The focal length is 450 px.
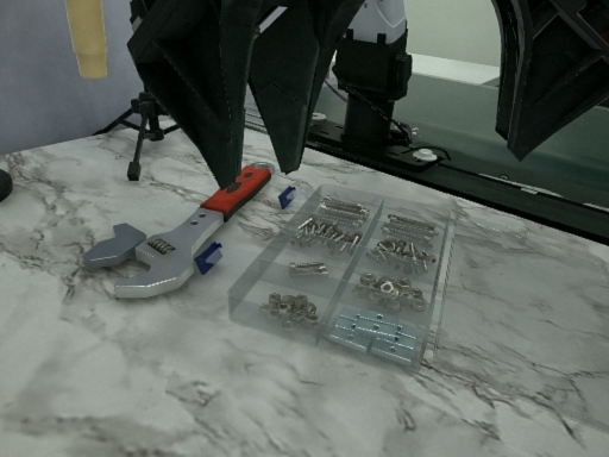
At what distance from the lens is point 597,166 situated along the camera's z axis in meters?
0.621

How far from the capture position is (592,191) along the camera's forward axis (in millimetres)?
539

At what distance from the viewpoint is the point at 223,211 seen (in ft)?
1.318

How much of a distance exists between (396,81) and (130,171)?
1.054ft

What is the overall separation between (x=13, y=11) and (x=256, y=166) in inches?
12.63

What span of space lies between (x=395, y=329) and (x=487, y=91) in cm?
90.0

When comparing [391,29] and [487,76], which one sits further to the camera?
[487,76]

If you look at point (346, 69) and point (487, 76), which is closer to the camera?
point (346, 69)

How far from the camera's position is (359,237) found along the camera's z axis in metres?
0.389

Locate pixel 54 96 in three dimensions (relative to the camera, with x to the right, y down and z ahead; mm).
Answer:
(-313, -164, 568)

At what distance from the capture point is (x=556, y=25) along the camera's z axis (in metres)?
0.275

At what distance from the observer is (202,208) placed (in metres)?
0.404

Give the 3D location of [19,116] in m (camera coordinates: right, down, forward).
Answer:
(-0.341, -0.135, 0.544)

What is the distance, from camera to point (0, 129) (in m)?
0.533

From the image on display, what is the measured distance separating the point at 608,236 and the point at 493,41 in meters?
1.431

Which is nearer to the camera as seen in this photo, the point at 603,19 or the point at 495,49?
the point at 603,19

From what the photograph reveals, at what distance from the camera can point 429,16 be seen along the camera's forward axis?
1.743 meters
